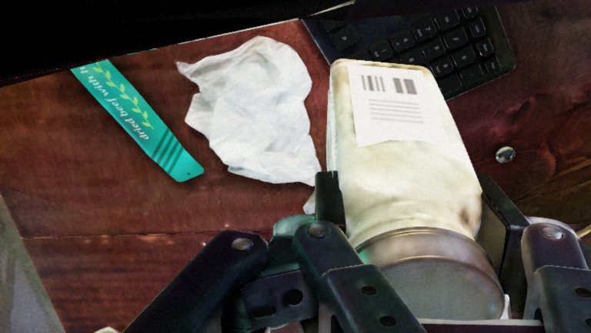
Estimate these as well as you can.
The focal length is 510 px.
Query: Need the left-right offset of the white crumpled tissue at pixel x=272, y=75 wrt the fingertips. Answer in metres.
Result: left by 0.058
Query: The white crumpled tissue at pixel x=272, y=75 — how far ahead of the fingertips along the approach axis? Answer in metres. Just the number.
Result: 0.288
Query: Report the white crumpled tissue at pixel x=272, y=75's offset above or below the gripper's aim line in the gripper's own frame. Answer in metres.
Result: down by 0.026
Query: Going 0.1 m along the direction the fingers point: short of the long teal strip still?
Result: yes
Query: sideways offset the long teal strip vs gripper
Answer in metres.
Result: left by 0.189
